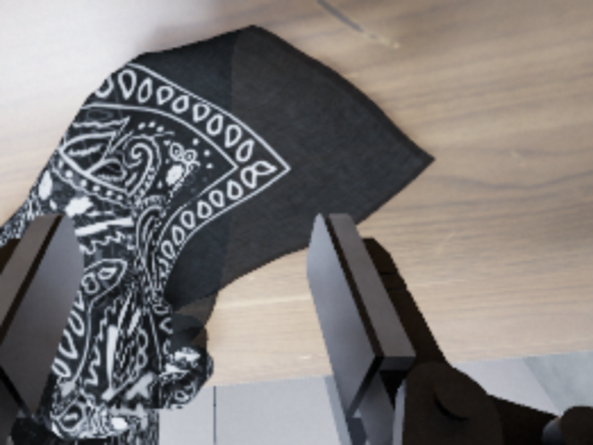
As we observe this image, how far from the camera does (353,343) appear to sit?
75mm

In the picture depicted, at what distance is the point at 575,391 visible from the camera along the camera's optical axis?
1045 mm

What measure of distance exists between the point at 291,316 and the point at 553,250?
15.5 cm

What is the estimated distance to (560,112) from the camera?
0.192m

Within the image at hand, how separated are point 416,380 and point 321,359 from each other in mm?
264

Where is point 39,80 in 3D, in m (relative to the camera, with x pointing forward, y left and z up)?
(0.128, 0.103, 0.057)

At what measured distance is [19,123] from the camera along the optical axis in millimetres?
137

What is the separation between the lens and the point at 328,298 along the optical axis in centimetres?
8.8

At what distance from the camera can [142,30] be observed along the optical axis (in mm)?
126

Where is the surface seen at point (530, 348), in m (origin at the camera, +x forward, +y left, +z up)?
(0.344, -0.163, -0.091)

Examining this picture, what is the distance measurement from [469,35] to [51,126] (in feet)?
0.563

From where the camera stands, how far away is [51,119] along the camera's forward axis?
0.456 ft

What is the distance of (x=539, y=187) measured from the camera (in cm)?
22.3

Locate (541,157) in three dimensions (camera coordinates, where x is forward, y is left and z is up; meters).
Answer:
(0.209, -0.108, 0.032)

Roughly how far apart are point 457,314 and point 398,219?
0.111 m

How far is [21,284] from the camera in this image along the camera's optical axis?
0.062 metres
